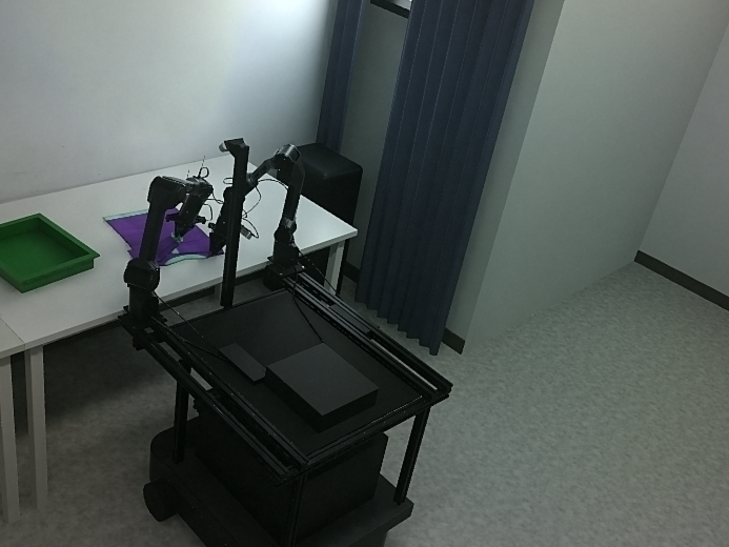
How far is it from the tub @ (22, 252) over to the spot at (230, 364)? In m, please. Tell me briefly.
Straight line: 0.86 m.

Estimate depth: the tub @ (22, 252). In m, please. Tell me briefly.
Close to 2.81 m.

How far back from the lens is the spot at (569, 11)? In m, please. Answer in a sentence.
It's 3.24 m away.

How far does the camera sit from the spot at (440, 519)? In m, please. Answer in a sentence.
I'd estimate 3.12 m.

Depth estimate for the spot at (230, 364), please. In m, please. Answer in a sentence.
The spot at (230, 364) sits about 2.55 m away.

